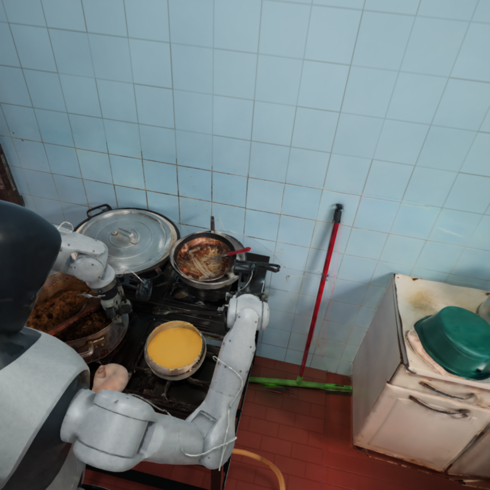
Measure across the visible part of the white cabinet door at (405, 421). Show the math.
True size ≈ 42.4 cm
Edge pixels: (369, 410), (471, 442)
Size in the image = sqrt((471 - 369)^2 + (442 - 410)^2) = 107 px
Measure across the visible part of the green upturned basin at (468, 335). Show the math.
True size ≈ 25.2 cm
Edge pixels: (451, 305), (451, 374)
Size in the image = 374 - 305 = 69 px
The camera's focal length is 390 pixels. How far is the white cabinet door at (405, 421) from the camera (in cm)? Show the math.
Depth = focal length * true size / size in the image = 390 * 42.4 / 107 = 154.5 cm
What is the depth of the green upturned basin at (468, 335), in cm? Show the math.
Depth = focal length * true size / size in the image = 390 * 25.2 / 69 = 142.4 cm
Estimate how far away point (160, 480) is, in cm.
159.3
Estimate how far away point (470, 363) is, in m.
1.289
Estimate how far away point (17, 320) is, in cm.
66.4
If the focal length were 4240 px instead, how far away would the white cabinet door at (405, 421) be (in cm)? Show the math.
Depth = focal length * true size / size in the image = 4240 * 42.4 / 107 = 1680.1 cm
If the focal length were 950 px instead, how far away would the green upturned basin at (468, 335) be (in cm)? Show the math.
Depth = focal length * true size / size in the image = 950 * 25.2 / 69 = 347.0 cm
